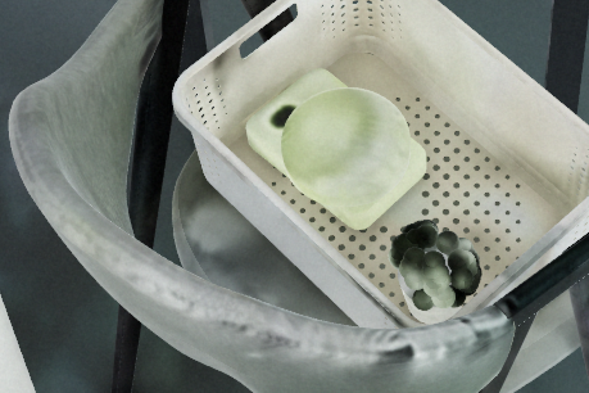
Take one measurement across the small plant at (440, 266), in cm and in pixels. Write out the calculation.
True size ≈ 7.7 cm
Edge pixels: (399, 283), (477, 252)
Apparent size = √((477 - 399)² + (283 - 252)²) = 84 px
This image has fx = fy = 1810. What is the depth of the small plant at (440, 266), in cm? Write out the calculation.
Depth = focal length × true size / apparent size = 1810 × 7.7 / 84 = 165.9 cm
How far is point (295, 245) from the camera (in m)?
1.679
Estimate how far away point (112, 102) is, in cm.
165.4
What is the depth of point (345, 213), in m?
1.731
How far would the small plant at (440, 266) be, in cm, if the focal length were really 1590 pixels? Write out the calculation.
Depth = focal length × true size / apparent size = 1590 × 7.7 / 84 = 145.8 cm
